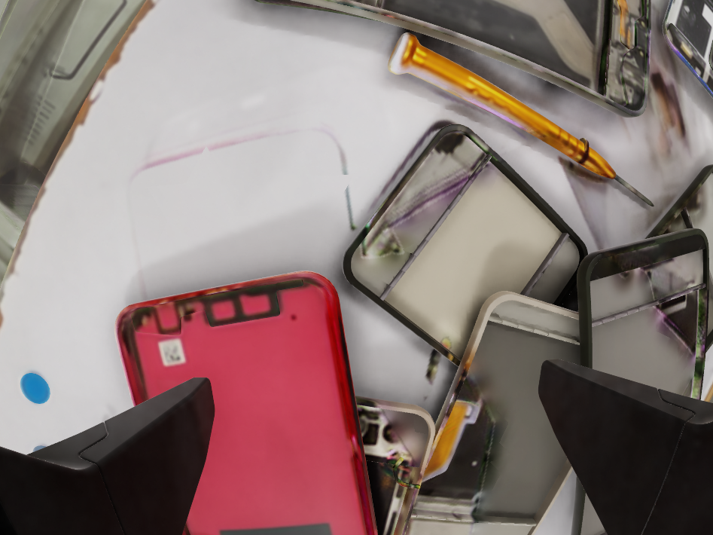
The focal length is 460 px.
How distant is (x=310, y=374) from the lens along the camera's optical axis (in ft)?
0.474

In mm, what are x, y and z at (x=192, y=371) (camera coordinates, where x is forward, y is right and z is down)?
(144, -55, 34)

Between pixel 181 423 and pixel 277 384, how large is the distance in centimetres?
6.1

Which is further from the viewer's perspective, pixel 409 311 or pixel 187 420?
pixel 409 311

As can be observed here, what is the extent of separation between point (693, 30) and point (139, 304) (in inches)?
10.56

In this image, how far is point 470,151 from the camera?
15.1cm

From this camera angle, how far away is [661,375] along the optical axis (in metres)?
0.160

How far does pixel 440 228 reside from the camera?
0.508 feet

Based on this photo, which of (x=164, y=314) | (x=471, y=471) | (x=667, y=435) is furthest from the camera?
(x=471, y=471)

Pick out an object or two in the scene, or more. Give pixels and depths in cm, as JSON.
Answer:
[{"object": "small orange screwdriver", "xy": [440, 73], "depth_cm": 14.2}]

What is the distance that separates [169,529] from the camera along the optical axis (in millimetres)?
74

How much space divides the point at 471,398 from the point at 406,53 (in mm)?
121

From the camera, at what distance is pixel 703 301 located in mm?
156

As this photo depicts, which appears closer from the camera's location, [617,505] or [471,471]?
[617,505]

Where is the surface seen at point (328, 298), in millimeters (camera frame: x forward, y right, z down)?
(141, -9, 9)

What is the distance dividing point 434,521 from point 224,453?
89mm

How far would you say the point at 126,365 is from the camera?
13.9cm

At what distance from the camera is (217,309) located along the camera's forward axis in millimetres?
140
